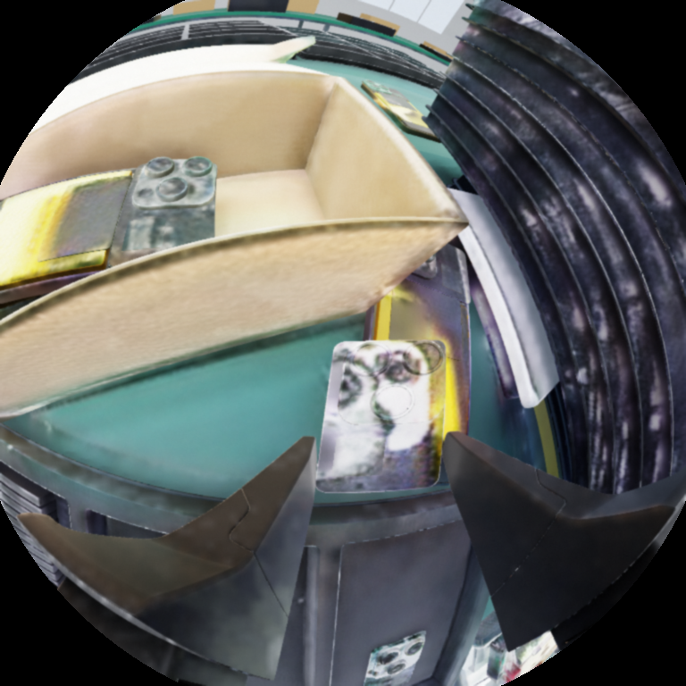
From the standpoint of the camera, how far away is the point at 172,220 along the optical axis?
0.085 meters

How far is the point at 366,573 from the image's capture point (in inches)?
3.74

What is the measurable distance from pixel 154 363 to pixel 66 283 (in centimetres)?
5.4

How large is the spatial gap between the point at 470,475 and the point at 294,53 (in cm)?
27.5

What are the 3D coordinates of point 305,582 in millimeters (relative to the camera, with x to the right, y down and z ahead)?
(-17, 112, 84)

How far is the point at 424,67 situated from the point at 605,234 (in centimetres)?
86.2

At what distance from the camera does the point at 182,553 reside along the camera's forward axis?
2.4 centimetres

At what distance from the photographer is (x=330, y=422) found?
0.088 m

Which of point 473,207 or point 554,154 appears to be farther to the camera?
point 473,207

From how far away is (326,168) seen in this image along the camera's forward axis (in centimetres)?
13.0

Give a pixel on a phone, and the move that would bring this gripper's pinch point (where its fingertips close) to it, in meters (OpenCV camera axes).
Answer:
[405,116], offset (0.067, -0.322, 0.153)

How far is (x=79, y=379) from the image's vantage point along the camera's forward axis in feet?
0.217

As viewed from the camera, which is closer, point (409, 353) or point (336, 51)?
point (409, 353)

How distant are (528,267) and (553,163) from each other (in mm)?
66

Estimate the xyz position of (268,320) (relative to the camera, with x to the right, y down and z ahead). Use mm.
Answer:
(-28, -9, 96)

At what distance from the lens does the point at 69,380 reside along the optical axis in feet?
0.202

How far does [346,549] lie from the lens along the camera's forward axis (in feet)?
0.317
